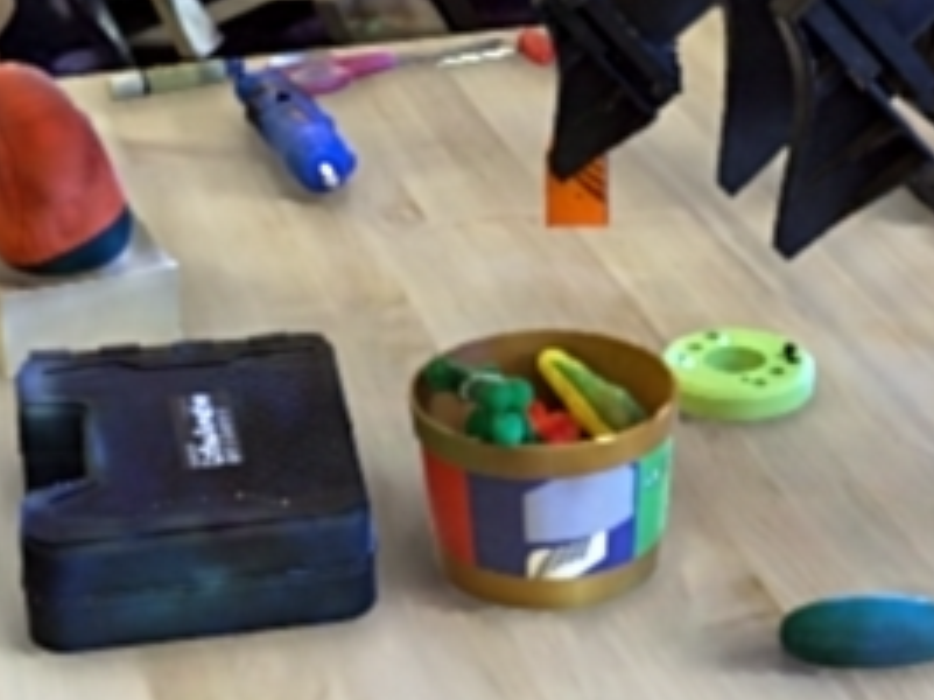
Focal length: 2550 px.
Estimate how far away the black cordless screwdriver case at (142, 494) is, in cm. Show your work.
True size ≈ 17.0 cm
Edge pixels: (21, 504), (363, 478)
Apparent size = sqrt((363 - 21)^2 + (504 - 478)^2) = 343 px
Depth = focal length * true size / apparent size = 2550 * 17.0 / 343 = 126.4 cm
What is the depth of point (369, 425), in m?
1.48
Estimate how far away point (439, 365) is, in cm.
129.0
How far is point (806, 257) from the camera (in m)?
1.69
